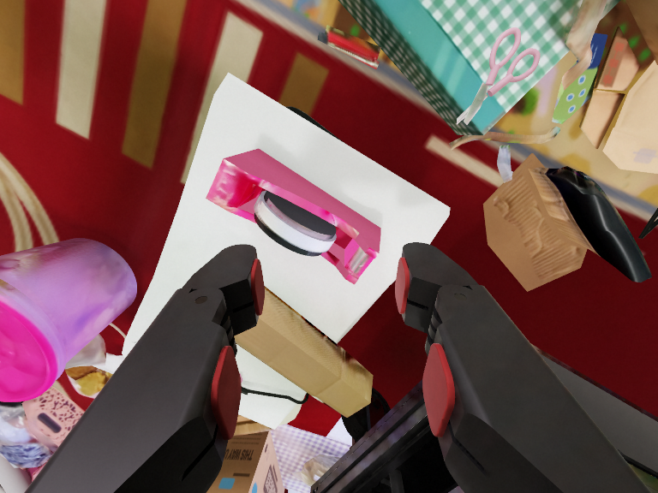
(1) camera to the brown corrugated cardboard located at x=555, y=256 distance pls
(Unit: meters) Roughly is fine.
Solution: 0.54 meters
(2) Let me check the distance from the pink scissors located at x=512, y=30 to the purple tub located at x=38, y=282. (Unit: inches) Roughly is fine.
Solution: 32 inches
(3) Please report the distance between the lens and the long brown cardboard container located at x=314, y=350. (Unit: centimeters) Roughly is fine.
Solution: 36 centimeters
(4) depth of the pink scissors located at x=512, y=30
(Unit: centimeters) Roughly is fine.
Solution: 32 centimeters
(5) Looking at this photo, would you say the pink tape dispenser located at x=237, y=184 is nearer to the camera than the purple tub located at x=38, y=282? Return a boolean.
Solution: true
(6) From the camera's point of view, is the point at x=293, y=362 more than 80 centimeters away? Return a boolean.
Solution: false
